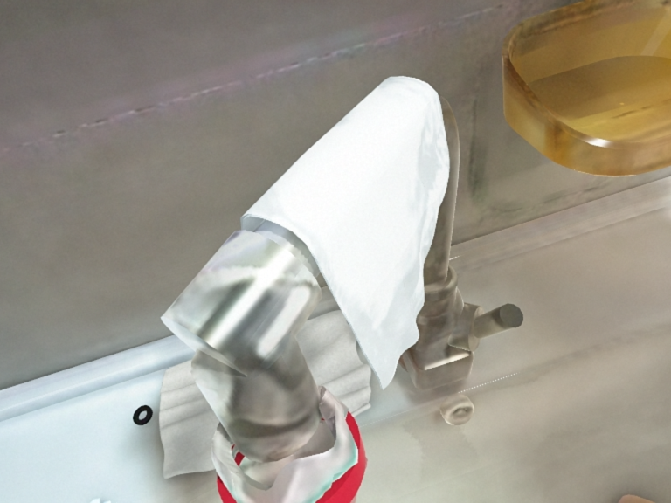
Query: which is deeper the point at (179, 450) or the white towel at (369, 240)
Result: point at (179, 450)
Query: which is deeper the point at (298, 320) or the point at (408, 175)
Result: point at (408, 175)
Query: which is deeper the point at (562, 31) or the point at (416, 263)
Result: point at (562, 31)
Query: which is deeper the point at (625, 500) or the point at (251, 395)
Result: point at (625, 500)
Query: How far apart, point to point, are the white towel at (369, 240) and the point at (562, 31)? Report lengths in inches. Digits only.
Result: 9.4
